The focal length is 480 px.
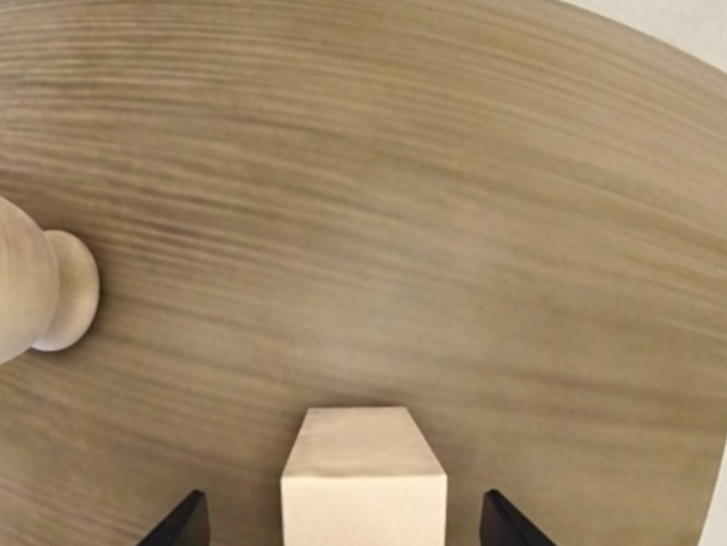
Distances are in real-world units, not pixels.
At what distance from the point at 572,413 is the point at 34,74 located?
0.766 feet

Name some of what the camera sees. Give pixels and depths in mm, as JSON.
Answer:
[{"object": "light wooden egg cup", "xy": [41, 291], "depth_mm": 101}]

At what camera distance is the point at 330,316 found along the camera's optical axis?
0.14 m

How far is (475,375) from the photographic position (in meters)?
0.14

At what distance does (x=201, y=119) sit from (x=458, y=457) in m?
0.14

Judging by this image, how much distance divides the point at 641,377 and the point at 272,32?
0.17m

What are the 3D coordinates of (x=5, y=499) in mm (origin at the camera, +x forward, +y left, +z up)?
(130, 135, -85)

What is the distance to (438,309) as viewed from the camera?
0.468 feet

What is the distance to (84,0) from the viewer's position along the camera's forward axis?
15.0 cm

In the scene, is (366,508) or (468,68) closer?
(366,508)

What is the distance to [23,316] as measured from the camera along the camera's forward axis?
3.72 inches

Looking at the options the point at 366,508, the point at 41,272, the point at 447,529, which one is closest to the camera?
the point at 366,508

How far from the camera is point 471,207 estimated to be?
0.15 metres

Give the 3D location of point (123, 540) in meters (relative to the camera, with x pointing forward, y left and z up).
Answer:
(0.131, 0.082, -0.091)

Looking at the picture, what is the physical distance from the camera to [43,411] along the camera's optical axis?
0.13m

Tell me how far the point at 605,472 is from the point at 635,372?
35 millimetres

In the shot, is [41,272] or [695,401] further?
[695,401]

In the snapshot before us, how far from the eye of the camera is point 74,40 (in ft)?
0.48
